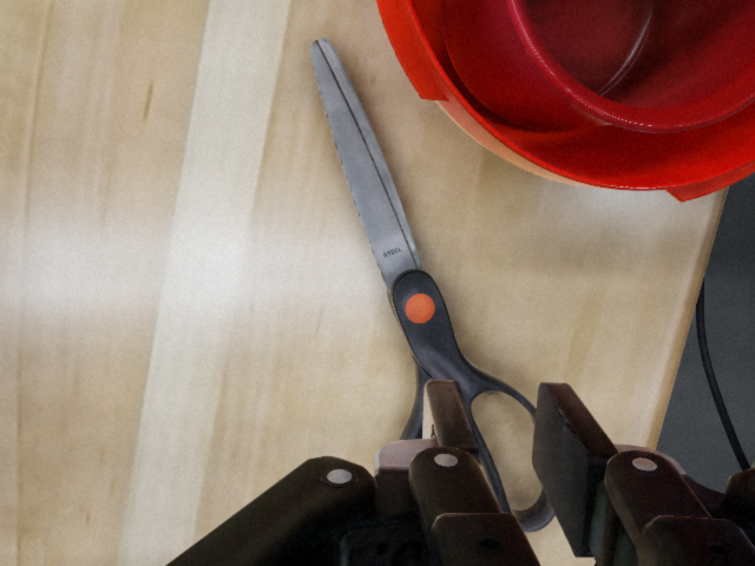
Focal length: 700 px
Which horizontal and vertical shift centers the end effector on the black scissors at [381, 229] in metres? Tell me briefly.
Just 0.024 m to the left and 0.027 m up.

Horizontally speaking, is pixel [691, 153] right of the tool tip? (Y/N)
Y.

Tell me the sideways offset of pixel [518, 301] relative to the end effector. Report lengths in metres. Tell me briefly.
About 0.029 m to the right, I think.

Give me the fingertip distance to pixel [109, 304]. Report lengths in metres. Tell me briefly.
0.152 m in a straight line.

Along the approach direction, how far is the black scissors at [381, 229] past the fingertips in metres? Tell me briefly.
I'd say 0.095 m.

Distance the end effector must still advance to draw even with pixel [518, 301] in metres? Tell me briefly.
Around 0.108 m forward.

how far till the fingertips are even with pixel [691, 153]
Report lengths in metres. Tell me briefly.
It's 0.062 m.

